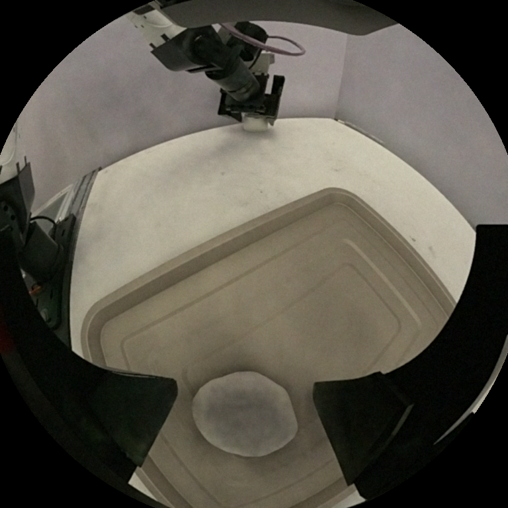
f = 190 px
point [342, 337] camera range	12.8 centimetres.
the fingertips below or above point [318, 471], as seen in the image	Above.
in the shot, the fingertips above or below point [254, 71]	Below.
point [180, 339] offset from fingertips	Left by 5.0 centimetres; up by 0.5 centimetres; forward by 4.0 centimetres.
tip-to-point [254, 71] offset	Right by 0.8 centimetres; up by 41.1 centimetres; forward by 18.3 centimetres.
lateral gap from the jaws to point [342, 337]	Right by 7.7 centimetres.
